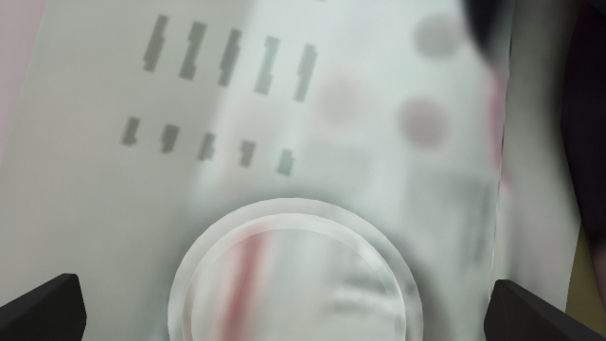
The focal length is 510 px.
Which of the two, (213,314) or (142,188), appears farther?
(142,188)

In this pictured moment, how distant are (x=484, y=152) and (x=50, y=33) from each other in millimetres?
146

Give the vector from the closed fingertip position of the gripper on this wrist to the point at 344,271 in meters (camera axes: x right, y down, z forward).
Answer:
(0.014, -0.004, 0.012)

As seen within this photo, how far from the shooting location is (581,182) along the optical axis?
0.15 metres

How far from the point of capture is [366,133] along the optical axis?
0.16m

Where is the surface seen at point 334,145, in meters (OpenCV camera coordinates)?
(0.010, -0.008, 0.161)

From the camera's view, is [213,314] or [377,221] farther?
[377,221]

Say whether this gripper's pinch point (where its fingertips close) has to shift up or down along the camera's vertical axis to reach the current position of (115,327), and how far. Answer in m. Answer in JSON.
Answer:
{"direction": "down", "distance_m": 0.018}

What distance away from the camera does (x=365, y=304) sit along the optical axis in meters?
0.12

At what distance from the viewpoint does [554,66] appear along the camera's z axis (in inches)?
6.42

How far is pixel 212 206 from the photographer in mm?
158

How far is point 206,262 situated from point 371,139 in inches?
2.59

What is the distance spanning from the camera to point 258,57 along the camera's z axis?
0.17 metres

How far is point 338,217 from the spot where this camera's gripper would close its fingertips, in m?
0.04

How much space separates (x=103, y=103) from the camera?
0.540 ft

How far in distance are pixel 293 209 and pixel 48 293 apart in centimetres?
6.8

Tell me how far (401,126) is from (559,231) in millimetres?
56

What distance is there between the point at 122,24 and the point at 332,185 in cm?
8.8

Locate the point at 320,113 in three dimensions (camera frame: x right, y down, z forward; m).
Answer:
(0.006, -0.018, 0.163)

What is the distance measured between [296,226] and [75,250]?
7.4cm

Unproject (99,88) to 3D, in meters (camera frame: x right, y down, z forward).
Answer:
(-0.066, -0.026, 0.165)

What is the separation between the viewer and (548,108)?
161mm

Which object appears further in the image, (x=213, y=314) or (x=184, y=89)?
(x=184, y=89)

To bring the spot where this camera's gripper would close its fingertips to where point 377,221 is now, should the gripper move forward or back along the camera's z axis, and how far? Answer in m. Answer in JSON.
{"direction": "forward", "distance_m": 0.045}

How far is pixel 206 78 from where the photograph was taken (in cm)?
16.6
